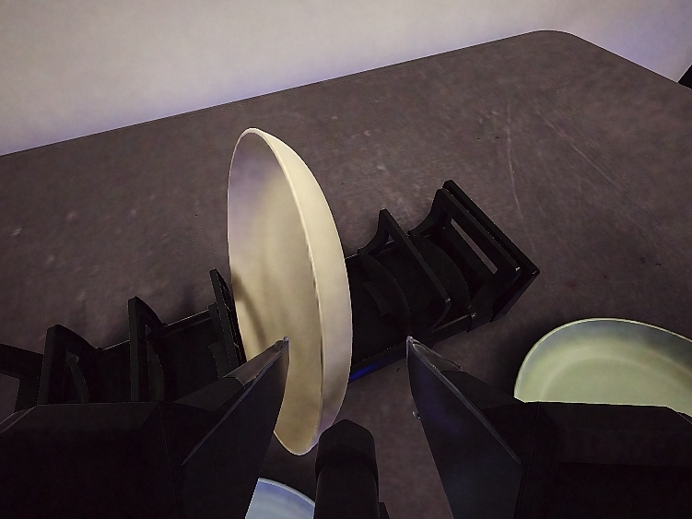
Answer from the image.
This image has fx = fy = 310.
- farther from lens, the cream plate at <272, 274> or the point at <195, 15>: The point at <195, 15>.
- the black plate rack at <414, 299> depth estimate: 293 millimetres.
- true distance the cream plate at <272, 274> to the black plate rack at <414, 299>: 135 millimetres.
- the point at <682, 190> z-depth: 364 millimetres.
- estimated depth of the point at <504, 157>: 417 millimetres.
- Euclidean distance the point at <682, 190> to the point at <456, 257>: 313 millimetres.
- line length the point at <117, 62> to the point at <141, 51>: 39 millimetres.
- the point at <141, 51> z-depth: 455 millimetres.
